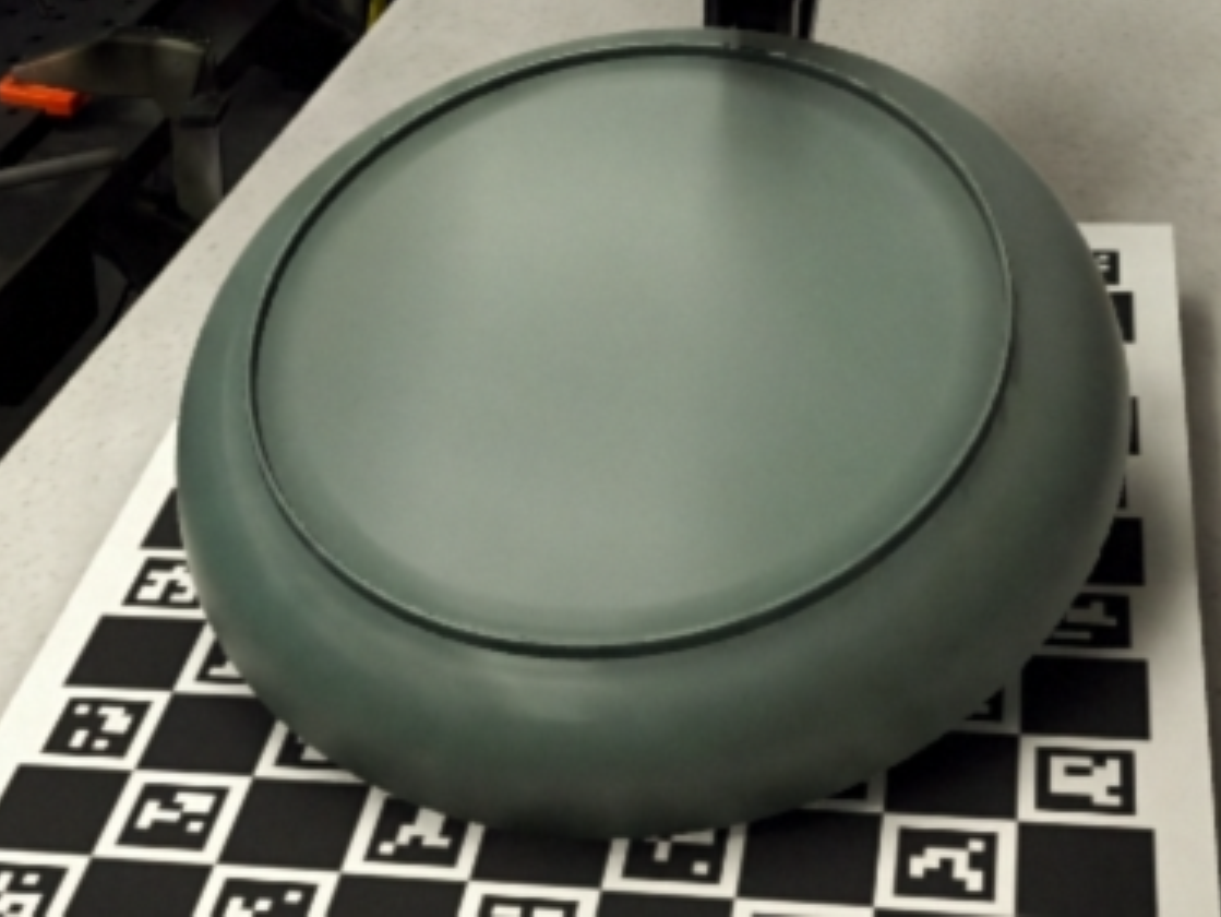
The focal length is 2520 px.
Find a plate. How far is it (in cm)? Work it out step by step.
Position in the image: (603, 512)
Edge pixels: (183, 550), (1115, 316)
Size in the image = sqrt((1115 - 183)^2 + (550 - 316)^2) = 961 px
True size: about 23.6 cm
Depth = focal length * true size / size in the image = 2520 * 23.6 / 961 = 61.9 cm
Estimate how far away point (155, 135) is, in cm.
113.4
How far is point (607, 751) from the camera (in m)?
0.563
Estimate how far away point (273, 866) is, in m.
0.577
